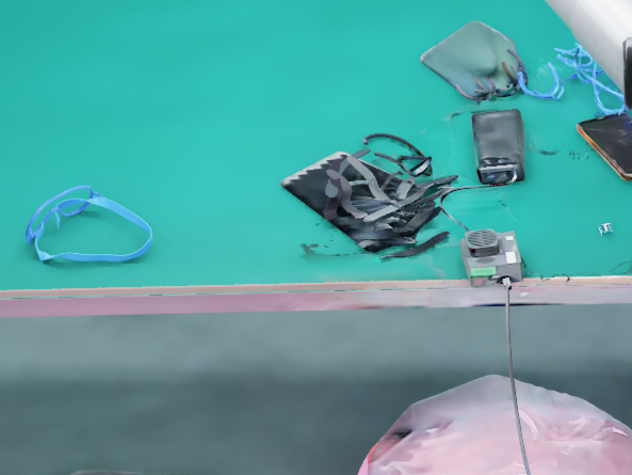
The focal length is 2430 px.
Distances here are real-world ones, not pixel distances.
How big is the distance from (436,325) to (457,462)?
0.767 m

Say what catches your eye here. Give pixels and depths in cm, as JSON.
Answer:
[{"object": "black phone", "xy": [625, 157], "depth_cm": 340.4}, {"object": "black power bank", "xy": [503, 132], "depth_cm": 345.2}, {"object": "grey power box", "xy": [500, 250], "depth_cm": 321.0}]

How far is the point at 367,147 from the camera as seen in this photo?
3.505 meters

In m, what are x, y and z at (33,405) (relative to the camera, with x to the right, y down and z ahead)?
(-0.495, 0.293, 4.256)

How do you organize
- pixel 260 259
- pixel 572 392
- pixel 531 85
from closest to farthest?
1. pixel 260 259
2. pixel 531 85
3. pixel 572 392

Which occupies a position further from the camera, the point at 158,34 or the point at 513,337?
the point at 513,337

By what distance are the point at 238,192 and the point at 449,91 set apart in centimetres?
38.6

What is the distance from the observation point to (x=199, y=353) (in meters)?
4.335

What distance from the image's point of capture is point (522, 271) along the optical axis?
3.220m

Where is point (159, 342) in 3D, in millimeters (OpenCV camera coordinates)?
(-282, 188, 4375)

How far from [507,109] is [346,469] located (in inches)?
30.77

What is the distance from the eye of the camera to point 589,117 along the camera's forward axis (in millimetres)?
3516

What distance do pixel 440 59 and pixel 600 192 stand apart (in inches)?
17.01

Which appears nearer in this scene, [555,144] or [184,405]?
[555,144]

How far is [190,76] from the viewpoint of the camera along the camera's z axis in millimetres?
3717

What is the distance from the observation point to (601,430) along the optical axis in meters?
3.588

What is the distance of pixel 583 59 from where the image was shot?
365.3cm

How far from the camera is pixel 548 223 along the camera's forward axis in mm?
3306
